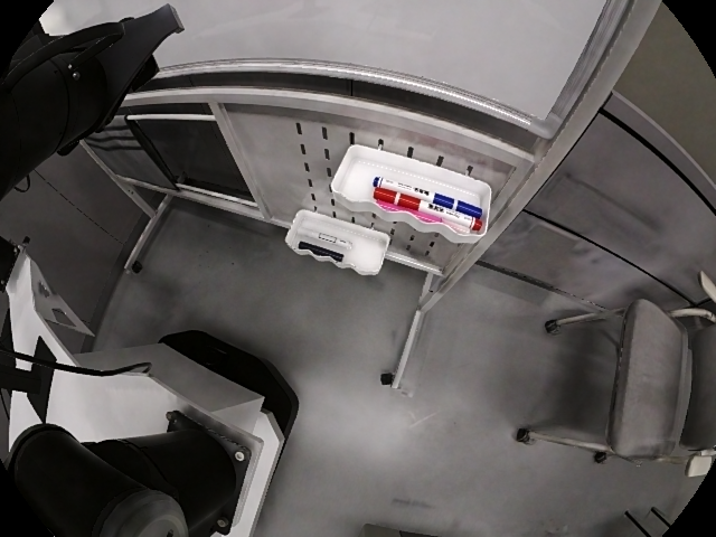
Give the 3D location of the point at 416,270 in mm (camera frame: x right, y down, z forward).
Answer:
(216, 6, 1015)

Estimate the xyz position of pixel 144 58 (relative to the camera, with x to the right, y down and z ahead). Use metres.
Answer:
(-0.125, -0.123, 0.096)

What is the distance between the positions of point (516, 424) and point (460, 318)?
1.537 feet

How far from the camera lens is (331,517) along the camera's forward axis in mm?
677

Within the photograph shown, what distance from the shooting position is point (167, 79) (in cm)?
57.9

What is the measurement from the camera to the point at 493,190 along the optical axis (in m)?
0.339

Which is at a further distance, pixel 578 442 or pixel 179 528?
pixel 578 442

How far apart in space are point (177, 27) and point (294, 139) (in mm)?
292

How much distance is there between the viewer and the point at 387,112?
27.9 cm

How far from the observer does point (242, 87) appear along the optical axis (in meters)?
0.308

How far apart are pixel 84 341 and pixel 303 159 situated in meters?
1.302

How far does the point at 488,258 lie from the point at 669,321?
720 millimetres

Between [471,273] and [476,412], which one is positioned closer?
[476,412]

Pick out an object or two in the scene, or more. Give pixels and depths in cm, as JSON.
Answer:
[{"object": "white plastic tray", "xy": [344, 184], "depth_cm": 36.2}, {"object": "grey chair", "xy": [650, 332], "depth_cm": 46.2}, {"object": "white marker", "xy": [303, 229], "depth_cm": 55.7}, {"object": "red marker", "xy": [463, 220], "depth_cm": 32.6}, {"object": "blue marker", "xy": [382, 181], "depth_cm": 34.4}]

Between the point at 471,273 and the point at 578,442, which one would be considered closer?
the point at 578,442

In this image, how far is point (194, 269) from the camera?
100.5cm

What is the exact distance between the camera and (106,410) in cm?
18.7

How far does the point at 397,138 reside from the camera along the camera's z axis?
1.054 feet
